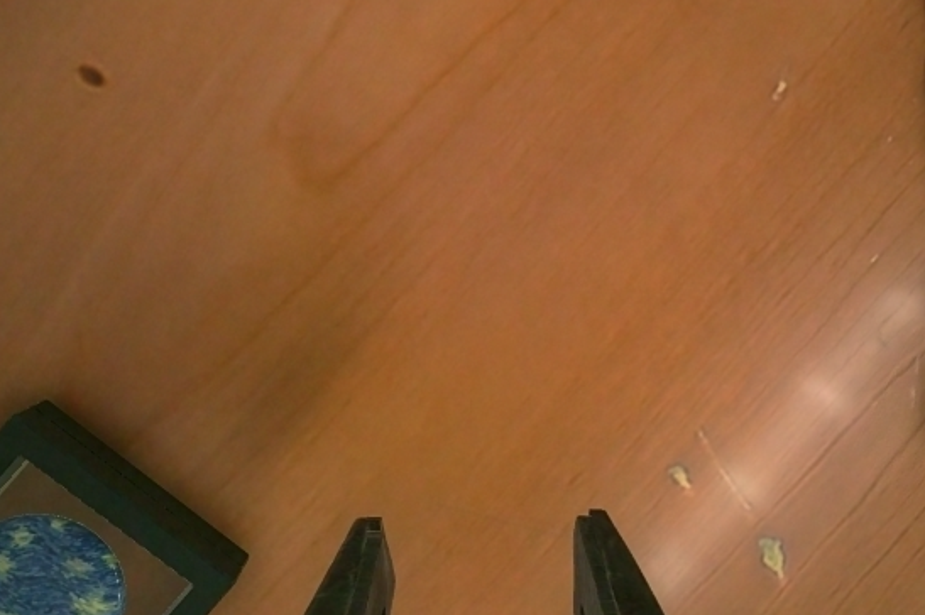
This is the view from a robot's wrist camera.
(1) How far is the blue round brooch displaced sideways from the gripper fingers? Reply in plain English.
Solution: 121 mm to the left, roughly.
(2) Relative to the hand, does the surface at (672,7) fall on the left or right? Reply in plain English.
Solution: I'm going with right.
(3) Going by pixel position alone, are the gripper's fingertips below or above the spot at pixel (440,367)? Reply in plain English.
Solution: The gripper's fingertips appear below the spot at pixel (440,367) in the photo.
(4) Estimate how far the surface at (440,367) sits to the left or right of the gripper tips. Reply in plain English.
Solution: 12 mm to the left.
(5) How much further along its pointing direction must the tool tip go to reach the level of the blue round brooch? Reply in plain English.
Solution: I'd say 17 mm.
